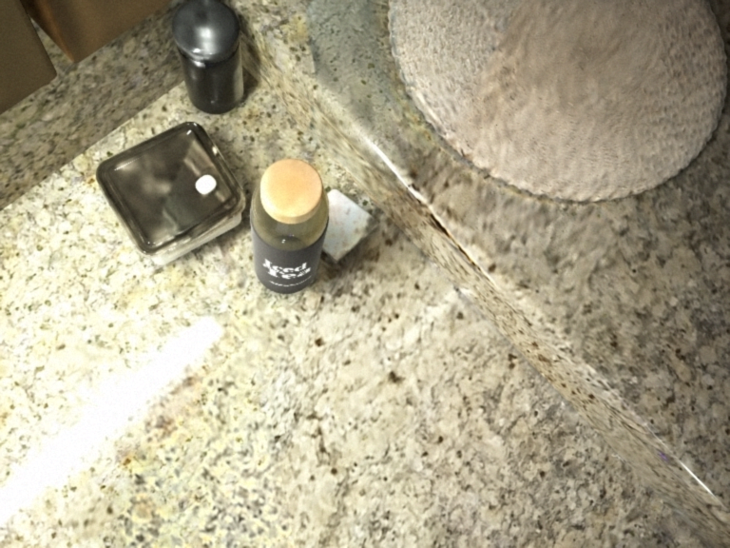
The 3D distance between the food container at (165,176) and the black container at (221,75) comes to 124 mm.
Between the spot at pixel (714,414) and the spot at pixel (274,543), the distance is 455 mm.
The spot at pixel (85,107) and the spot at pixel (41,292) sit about 201 mm from each other.
